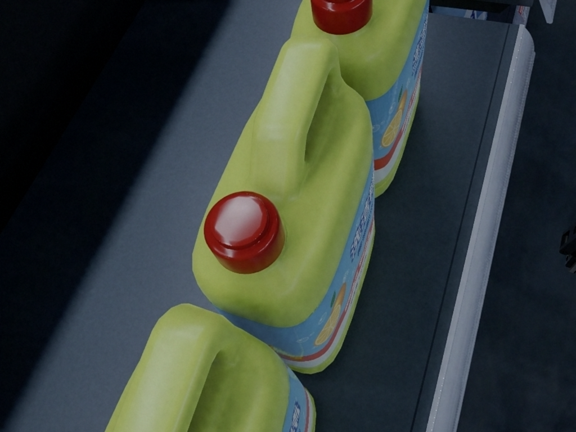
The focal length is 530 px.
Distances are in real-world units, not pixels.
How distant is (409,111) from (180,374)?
0.986 ft

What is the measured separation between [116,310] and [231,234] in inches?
10.38

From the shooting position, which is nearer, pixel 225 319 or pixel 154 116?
pixel 225 319

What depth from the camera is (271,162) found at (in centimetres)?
25.2

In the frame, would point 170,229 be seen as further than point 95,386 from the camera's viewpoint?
Yes

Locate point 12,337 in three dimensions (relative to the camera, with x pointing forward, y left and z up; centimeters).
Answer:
(45.1, 23.6, -10.4)

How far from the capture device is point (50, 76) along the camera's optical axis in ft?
1.678

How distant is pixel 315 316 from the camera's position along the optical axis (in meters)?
0.280

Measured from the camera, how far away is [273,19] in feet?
1.892

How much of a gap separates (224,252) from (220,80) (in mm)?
358

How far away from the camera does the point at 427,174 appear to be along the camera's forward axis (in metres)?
0.464

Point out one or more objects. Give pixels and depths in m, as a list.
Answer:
- detergent jug [300, 184]: 0.259 m

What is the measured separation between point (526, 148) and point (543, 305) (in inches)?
24.23

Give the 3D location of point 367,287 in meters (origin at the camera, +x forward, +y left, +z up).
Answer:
(0.426, -0.064, -0.058)

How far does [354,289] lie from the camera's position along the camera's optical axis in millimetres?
371

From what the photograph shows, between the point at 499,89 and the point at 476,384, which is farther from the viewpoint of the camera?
the point at 476,384

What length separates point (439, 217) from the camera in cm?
44.5

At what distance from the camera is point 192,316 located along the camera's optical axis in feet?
0.679
